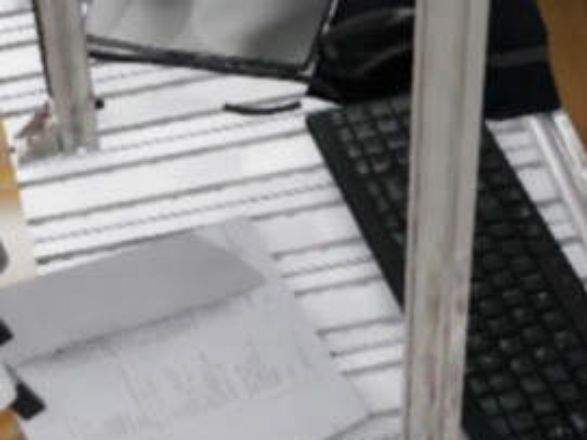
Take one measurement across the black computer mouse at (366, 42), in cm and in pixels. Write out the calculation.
Real size ≈ 5.2 cm
Opposite edges: (366, 13), (366, 80)
Size in the image = 80 - 13 = 67 px
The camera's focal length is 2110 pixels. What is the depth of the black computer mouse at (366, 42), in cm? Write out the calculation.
Depth = focal length * real size / size in the image = 2110 * 5.2 / 67 = 163.8 cm
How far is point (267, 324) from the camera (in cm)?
144.3
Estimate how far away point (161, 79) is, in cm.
163.5
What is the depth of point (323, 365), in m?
1.410
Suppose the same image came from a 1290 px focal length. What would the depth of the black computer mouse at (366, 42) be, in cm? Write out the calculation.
Depth = focal length * real size / size in the image = 1290 * 5.2 / 67 = 100.1 cm
